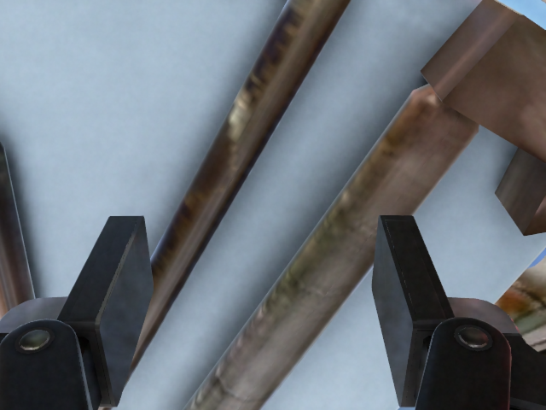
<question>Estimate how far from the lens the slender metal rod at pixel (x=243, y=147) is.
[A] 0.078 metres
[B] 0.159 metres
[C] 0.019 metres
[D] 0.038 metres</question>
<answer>B</answer>
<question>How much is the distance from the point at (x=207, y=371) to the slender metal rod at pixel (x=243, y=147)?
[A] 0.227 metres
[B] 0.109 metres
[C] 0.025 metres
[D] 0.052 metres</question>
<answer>B</answer>
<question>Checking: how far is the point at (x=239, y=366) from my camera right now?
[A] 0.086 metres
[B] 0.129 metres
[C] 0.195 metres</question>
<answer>C</answer>
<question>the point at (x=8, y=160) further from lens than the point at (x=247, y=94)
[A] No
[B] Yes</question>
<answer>B</answer>
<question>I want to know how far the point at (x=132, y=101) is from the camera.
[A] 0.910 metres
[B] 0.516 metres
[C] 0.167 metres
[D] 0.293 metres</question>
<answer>C</answer>
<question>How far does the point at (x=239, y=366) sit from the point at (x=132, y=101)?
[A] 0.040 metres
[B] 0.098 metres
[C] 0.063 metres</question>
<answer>B</answer>
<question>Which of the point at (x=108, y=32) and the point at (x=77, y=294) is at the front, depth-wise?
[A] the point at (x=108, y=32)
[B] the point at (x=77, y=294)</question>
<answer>B</answer>
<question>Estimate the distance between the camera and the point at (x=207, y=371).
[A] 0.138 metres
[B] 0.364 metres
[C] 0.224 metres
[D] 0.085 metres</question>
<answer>C</answer>
